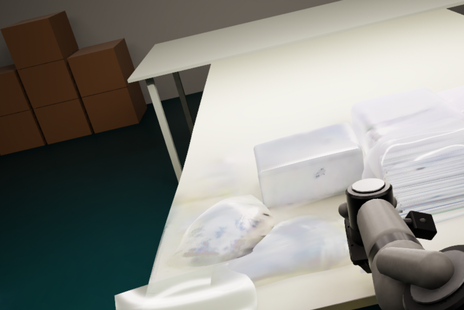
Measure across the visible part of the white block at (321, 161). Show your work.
Actual span ≈ 24.5 cm
Opposite edges: (258, 175), (362, 153)
Span in the image = √((362 − 258)² + (175 − 153)²) = 106 px
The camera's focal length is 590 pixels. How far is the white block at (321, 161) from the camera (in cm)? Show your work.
Distance = focal length × actual span / span in the image = 590 × 24.5 / 106 = 136.4 cm
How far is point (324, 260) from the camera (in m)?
1.105
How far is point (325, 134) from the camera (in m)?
1.441
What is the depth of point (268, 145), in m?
1.481
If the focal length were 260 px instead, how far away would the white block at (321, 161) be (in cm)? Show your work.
Distance = focal length × actual span / span in the image = 260 × 24.5 / 106 = 60.1 cm
